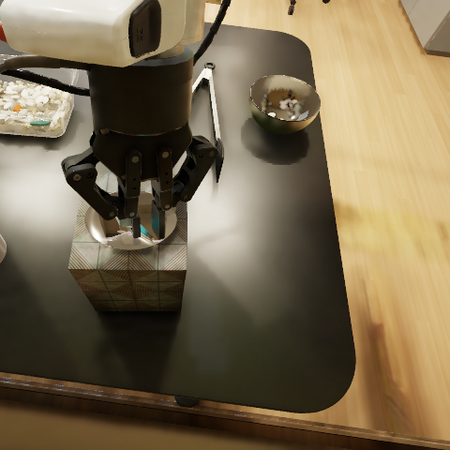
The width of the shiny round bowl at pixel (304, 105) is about 12.6 cm.
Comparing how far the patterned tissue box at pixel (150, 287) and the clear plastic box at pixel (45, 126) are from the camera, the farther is the clear plastic box.
